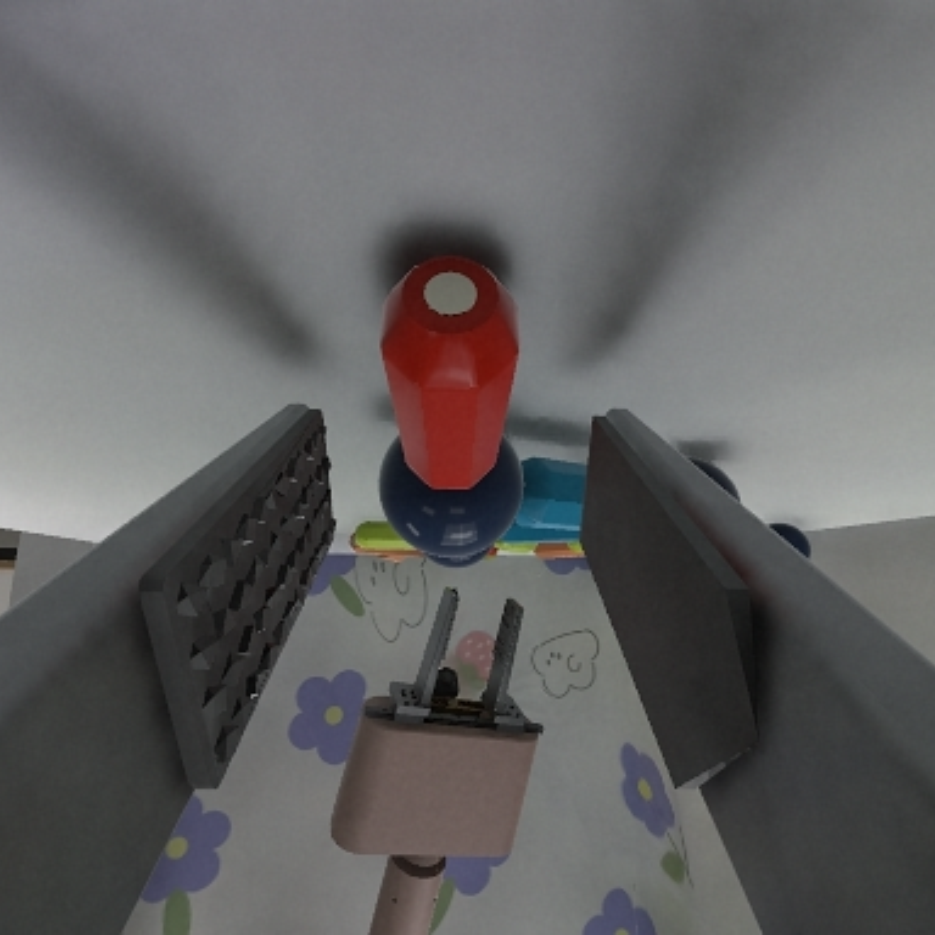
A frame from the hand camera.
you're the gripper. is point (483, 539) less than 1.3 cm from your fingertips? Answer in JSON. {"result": false}
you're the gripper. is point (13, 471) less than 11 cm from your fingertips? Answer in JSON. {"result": false}
